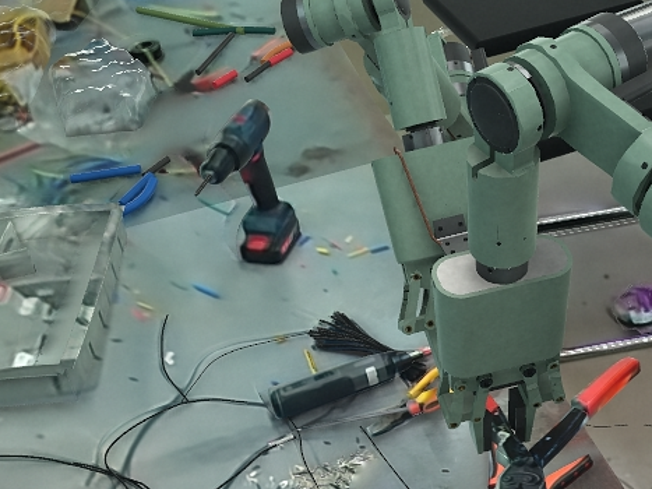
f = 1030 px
Query: Could you estimate how much farther the cardboard seen at (x=62, y=7) is from the camera than the dark blue cordless drill seen at (x=261, y=235) in m? Just the number.
Result: 0.93
Query: Which one is deeper in the image, the point at (x=168, y=444) or the clear bag seen at (x=85, y=91)?
Result: clear bag seen at (x=85, y=91)
Query: Looking at this photo, is the point at (x=190, y=326) farther from the camera than the point at (x=631, y=396)? Yes or no?
Result: No.
Query: Which is the more faraway one, the point at (x=175, y=44) or the point at (x=420, y=465)?
Result: point at (x=175, y=44)
